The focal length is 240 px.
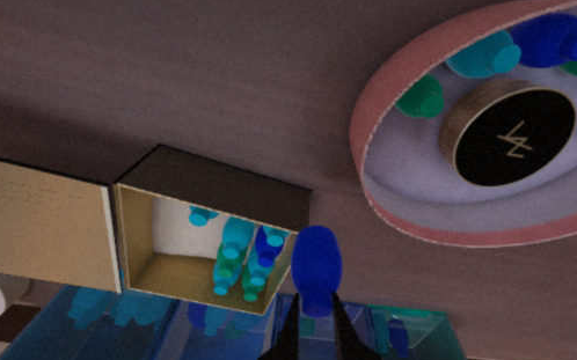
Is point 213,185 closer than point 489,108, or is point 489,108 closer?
point 489,108

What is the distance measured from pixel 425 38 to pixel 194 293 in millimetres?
280

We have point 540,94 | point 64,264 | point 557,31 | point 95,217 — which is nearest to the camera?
point 557,31

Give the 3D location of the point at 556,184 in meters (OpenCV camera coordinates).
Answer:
(0.228, 0.004, 0.180)

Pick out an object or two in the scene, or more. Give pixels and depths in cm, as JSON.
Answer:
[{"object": "box", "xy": [43, 213], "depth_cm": 17.3}, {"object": "round container", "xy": [513, 122], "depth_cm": 13.5}]

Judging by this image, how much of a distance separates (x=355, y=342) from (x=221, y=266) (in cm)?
15.7

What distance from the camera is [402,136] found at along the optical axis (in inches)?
6.91

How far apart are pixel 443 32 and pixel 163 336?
35.3 centimetres

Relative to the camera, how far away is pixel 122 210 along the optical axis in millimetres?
174

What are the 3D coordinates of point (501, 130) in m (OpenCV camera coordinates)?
(0.137, -0.032, 0.139)

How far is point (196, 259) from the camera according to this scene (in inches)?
10.64

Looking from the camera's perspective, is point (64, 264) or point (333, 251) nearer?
point (333, 251)

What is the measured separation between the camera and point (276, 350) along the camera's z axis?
81 millimetres

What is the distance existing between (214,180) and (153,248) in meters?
0.127

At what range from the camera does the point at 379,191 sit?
193 mm

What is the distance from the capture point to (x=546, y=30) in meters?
0.107

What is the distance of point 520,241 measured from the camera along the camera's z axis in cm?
16.6

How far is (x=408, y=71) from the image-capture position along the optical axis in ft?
0.382
